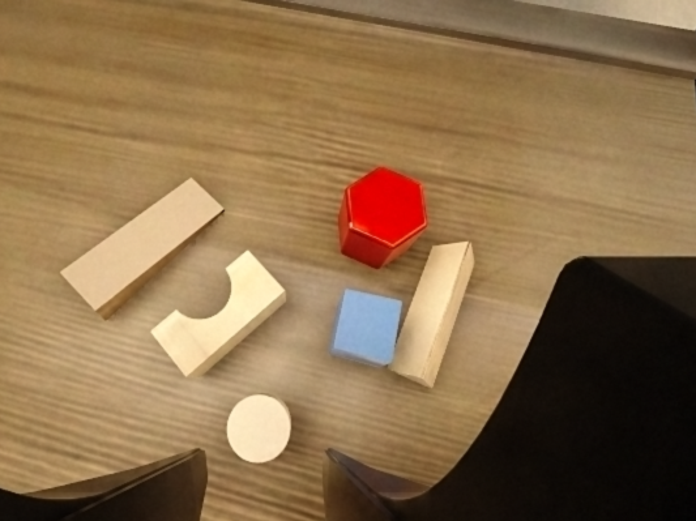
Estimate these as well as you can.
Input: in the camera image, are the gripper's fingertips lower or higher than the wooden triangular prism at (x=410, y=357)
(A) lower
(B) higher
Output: A
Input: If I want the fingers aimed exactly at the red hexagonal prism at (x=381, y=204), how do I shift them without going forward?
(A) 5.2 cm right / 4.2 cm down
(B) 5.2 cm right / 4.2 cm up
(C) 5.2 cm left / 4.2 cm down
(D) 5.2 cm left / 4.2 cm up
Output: B
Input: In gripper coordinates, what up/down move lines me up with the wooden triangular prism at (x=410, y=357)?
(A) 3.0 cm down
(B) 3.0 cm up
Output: A
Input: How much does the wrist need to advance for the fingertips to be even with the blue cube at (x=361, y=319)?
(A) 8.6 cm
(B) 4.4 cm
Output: A
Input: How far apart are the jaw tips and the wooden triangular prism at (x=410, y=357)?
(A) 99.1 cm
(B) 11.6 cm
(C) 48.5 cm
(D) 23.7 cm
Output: B
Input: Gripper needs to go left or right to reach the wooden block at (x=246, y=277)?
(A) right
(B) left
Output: B
